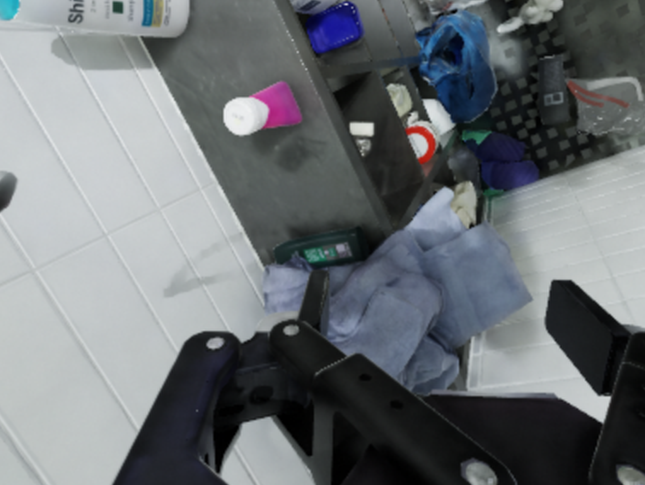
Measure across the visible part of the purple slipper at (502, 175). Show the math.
Actual size: about 17.8 cm
Endpoints: (483, 176), (538, 174)
Apparent size = sqrt((538 - 483)^2 + (176 - 174)^2) = 55 px
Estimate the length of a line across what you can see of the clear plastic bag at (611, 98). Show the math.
Actual size: about 15.2 cm
Endpoints: (610, 77), (613, 131)
Apparent size = sqrt((613 - 610)^2 + (131 - 77)^2) = 54 px
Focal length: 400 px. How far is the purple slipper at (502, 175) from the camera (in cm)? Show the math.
Depth = focal length * actual size / apparent size = 400 * 17.8 / 55 = 129.5 cm
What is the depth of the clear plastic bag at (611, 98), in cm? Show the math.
Depth = focal length * actual size / apparent size = 400 * 15.2 / 54 = 112.6 cm
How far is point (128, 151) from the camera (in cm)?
47.8
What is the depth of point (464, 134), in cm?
128.8
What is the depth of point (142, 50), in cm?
54.5
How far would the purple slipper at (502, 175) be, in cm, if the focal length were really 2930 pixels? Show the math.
Depth = focal length * actual size / apparent size = 2930 * 17.8 / 55 = 948.3 cm
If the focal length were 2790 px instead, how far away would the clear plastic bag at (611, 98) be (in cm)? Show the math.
Depth = focal length * actual size / apparent size = 2790 * 15.2 / 54 = 785.3 cm
